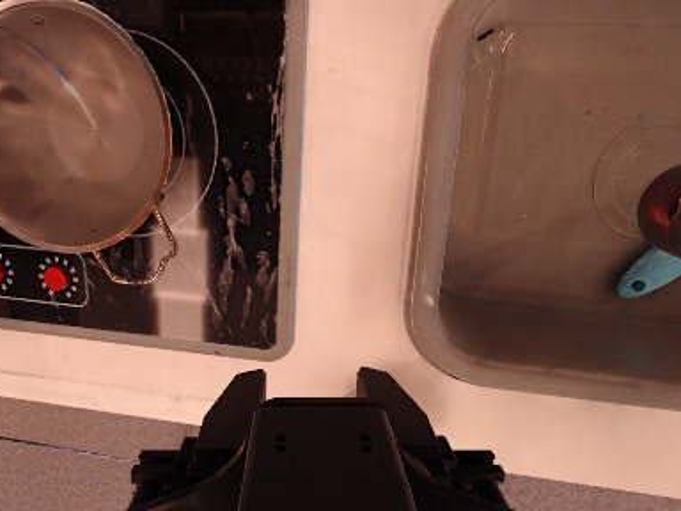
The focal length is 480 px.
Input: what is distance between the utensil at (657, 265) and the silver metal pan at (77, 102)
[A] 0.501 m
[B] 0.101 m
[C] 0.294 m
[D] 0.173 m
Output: [C] 0.294 m
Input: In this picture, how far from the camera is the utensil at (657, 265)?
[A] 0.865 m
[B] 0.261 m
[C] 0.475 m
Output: [B] 0.261 m
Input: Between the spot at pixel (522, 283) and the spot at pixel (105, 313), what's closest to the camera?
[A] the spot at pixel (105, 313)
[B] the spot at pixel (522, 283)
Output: [A] the spot at pixel (105, 313)
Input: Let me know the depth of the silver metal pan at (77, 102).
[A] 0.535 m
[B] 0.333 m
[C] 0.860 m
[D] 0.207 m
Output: [D] 0.207 m
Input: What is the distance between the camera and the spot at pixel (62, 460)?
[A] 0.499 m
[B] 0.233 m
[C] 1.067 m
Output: [C] 1.067 m
